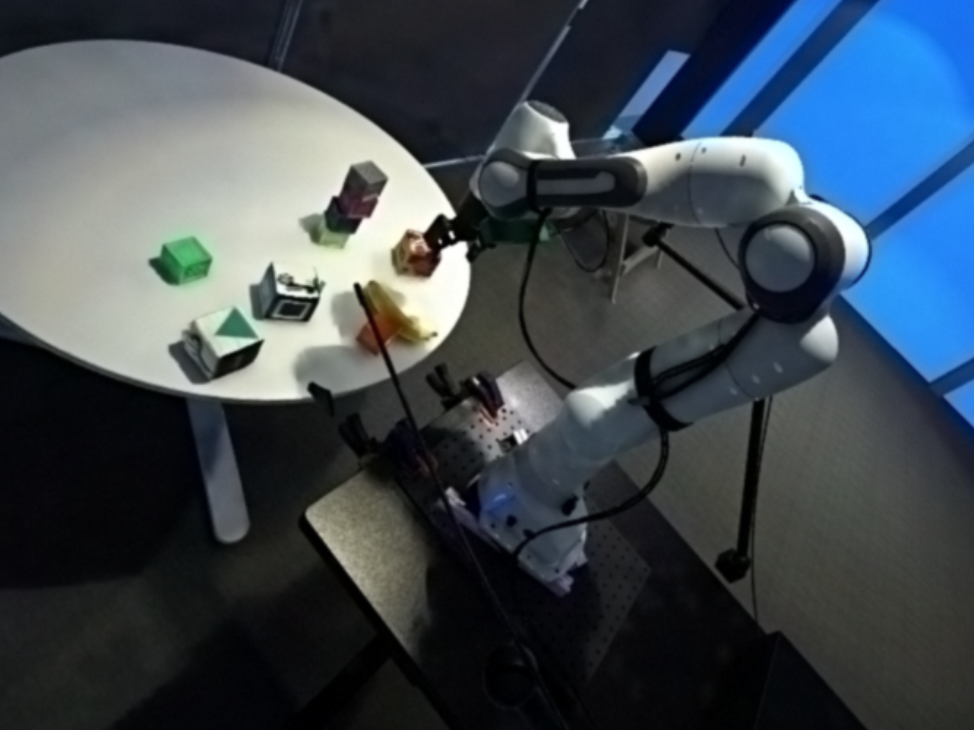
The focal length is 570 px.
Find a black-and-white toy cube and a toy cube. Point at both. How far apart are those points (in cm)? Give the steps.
Black-and-white toy cube: pixel (297, 299), depth: about 101.6 cm
Toy cube: pixel (227, 348), depth: about 88.1 cm
Difference across the image: about 9.0 cm
Depth difference = 101.6 - 88.1 = 13.5 cm
Total distance = sqrt(difference across the image^2 + depth difference^2) = sqrt(9.0^2 + 13.5^2) = 16.2 cm
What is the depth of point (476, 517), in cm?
95.4
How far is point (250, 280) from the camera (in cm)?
107.3
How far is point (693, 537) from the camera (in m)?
2.362
